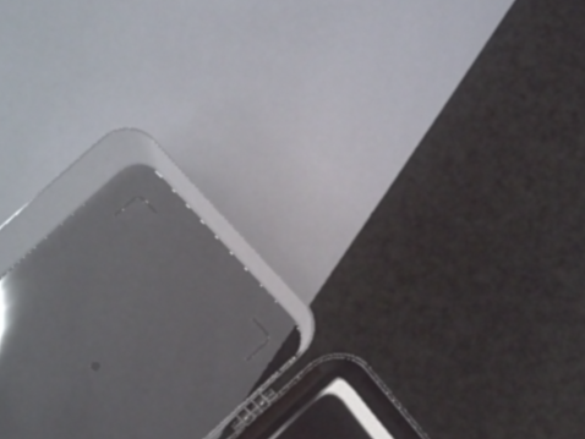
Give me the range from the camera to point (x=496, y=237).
Depth: 165.4 cm.
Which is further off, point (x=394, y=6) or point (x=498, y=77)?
point (x=498, y=77)
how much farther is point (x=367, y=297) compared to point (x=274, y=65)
Something like 67.0 cm.
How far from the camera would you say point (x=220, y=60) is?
Close to 96.8 cm.
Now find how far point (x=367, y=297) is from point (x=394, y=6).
Close to 69.8 cm.
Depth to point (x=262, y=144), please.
Looks like 96.0 cm.
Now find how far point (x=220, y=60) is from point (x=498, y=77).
approx 77.1 cm
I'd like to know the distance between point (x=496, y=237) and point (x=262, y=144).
Close to 73.9 cm.
